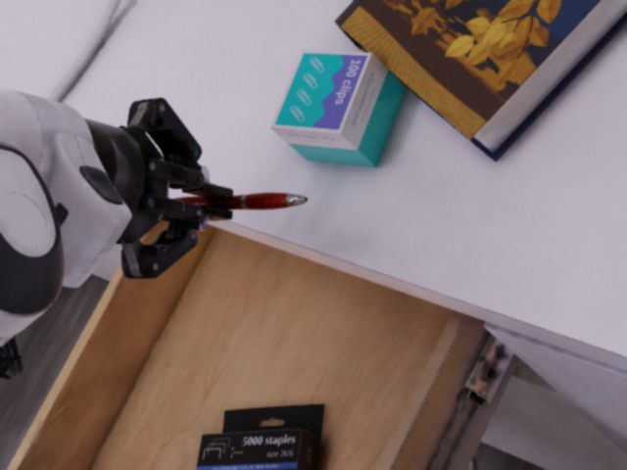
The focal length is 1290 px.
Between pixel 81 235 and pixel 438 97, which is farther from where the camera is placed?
pixel 438 97

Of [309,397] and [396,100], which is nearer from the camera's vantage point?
[396,100]

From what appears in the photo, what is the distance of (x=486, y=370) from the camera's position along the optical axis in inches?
40.33

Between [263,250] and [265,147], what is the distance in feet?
0.626

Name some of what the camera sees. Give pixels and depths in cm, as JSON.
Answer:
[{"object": "white power cord", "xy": [79, 63], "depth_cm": 126.3}]

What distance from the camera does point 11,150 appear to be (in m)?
0.731

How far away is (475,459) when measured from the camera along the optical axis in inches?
72.67

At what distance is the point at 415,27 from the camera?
99.9 cm

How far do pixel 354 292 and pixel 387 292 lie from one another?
0.036 metres

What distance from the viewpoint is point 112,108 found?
1.223 m

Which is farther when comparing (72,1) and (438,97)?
(72,1)

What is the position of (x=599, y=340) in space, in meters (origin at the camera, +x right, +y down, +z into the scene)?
(0.188, 0.069, 0.847)

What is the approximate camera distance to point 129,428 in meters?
1.251

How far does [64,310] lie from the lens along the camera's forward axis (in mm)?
2446

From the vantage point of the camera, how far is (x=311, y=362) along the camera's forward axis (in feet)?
3.831

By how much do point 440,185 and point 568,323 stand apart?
16.4 centimetres

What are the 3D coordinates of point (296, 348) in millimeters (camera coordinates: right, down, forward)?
(-16, 104, 1184)

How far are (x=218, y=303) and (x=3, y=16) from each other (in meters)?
0.410
